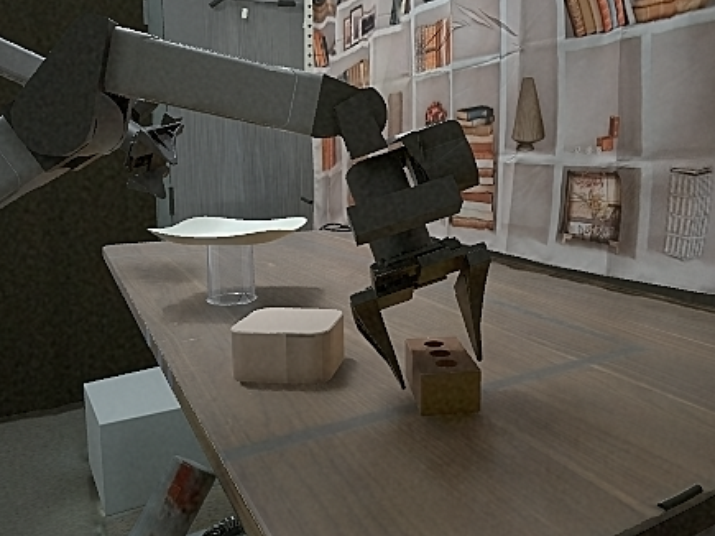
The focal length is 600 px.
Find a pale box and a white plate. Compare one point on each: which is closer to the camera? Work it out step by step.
Pale box: pixel (314, 346), depth ≈ 59.6 cm
White plate: pixel (229, 231), depth ≈ 102.3 cm
Comparison: 59.6 < 102.3
Closer to the camera: pale box
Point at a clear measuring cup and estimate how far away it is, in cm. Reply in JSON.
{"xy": [229, 286], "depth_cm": 91.7}
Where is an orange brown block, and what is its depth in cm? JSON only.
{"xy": [441, 369], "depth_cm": 53.2}
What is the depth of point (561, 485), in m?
0.42
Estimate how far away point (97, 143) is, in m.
0.54
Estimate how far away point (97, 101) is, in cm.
50.8
